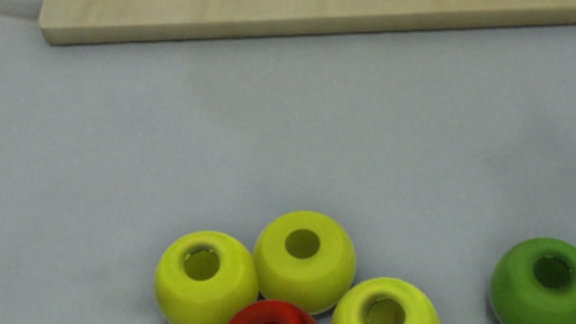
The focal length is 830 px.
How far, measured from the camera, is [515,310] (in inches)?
8.18

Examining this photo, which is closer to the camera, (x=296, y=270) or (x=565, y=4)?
(x=296, y=270)

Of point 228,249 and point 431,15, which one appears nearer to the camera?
point 228,249

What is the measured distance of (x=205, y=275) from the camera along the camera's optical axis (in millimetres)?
229

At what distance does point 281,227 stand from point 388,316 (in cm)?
3.7

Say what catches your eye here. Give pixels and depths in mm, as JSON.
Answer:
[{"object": "yellow bead", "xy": [293, 246], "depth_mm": 227}]

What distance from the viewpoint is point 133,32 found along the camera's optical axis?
0.293 meters

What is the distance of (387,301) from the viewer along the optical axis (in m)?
0.208

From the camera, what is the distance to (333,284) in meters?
0.215

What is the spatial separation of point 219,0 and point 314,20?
3.5 centimetres

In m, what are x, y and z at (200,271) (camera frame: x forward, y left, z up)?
(0.227, 0.024, -0.030)

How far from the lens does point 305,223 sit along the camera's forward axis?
22.2 centimetres

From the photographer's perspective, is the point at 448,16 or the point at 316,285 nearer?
the point at 316,285

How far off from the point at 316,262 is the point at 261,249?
0.015m

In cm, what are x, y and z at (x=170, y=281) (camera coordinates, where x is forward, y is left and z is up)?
(21.4, 3.0, -3.1)

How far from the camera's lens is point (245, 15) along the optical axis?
289 millimetres

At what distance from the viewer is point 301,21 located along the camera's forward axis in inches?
11.38
